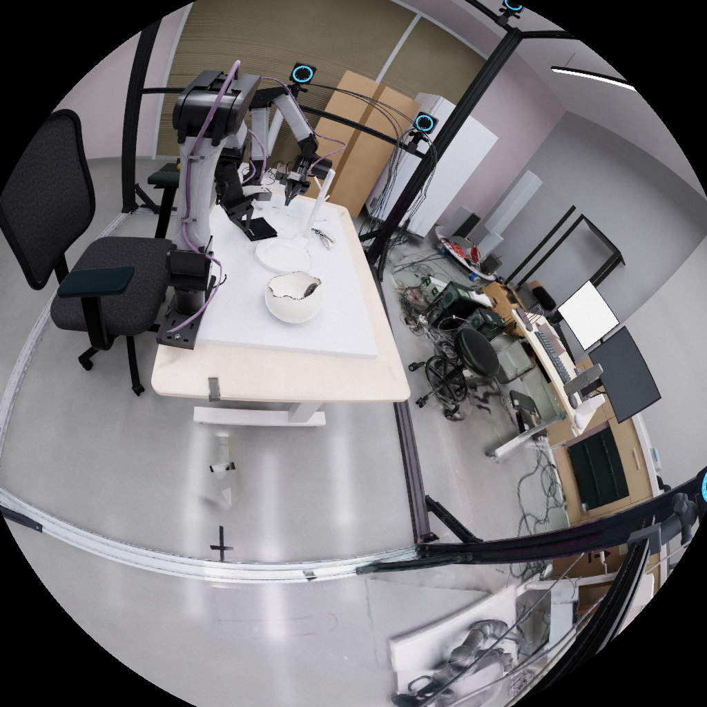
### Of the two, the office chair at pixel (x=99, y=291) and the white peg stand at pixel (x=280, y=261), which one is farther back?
white peg stand

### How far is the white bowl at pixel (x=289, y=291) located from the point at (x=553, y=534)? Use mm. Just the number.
1039

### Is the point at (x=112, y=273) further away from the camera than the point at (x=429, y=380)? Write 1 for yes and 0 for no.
0

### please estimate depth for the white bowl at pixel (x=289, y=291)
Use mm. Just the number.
641

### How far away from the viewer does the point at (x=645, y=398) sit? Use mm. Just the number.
789

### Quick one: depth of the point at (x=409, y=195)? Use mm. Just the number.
1626

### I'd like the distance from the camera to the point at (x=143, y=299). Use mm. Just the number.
663

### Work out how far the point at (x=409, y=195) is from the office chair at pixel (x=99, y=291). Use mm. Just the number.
1847

